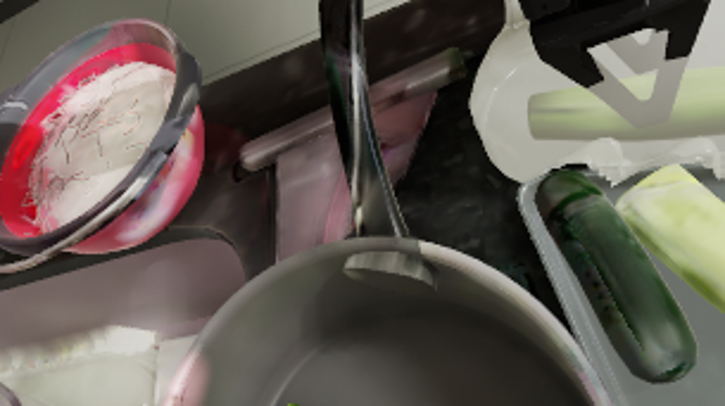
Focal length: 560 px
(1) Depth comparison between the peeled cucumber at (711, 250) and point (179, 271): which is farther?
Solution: My answer is point (179, 271).
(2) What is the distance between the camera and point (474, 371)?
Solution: 30.4 centimeters, roughly.
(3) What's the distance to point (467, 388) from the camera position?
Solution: Around 30.1 centimeters.
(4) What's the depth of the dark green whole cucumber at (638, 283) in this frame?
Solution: Around 26.7 centimeters.
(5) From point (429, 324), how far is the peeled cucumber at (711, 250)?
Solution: About 14.3 centimeters.
